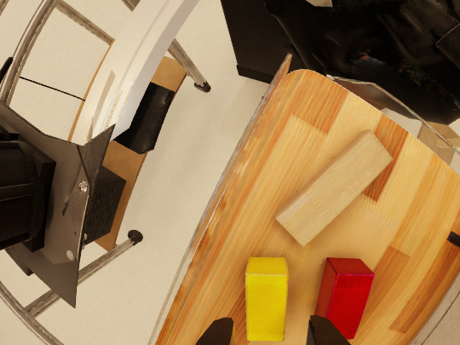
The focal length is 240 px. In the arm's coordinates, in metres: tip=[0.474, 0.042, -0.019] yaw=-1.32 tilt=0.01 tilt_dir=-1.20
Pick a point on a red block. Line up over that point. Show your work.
Red block: pixel (339, 297)
Spot straight below the gripper: (270, 306)
Gap right in the image ~ 0.048 m
Gap up in the image ~ 0.005 m
Image right, in the arm's axes = (cos(yaw), sin(yaw)) = (cos(-1.32), sin(-1.32)) = (0.248, -0.969)
Image up, in the arm's axes = (-sin(yaw), cos(yaw)) = (0.969, 0.248)
Move = gap right * image right + gap up * image up = 0.048 * (0.248, -0.969) + 0.005 * (0.969, 0.248) = (0.017, -0.045) m
New position = tip + move = (0.474, 0.042) + (0.017, -0.045) = (0.491, -0.003) m
Length of the move = sqrt(0.017**2 + (-0.045)**2) = 0.048 m
Lined up before moving (within 0.02 m)? 0.048 >= 0.02, so no
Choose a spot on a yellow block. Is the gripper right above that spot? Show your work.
Yellow block: pixel (270, 328)
Spot straight below the gripper: (270, 306)
Gap right in the image ~ 0.001 m
Gap up in the image ~ -0.020 m
Image right, in the arm's axes = (cos(yaw), sin(yaw)) = (cos(-1.32), sin(-1.32)) = (0.248, -0.969)
Image up, in the arm's axes = (-sin(yaw), cos(yaw)) = (0.969, 0.248)
Move = gap right * image right + gap up * image up = 0.001 * (0.248, -0.969) + (-0.020) * (0.969, 0.248) = (-0.019, -0.006) m
New position = tip + move = (0.474, 0.042) + (-0.019, -0.006) = (0.455, 0.036) m
Length of the move = sqrt((-0.019)**2 + (-0.006)**2) = 0.01992 m
Lined up (within 0.02 m)? 0.01992 < 0.02, so yes
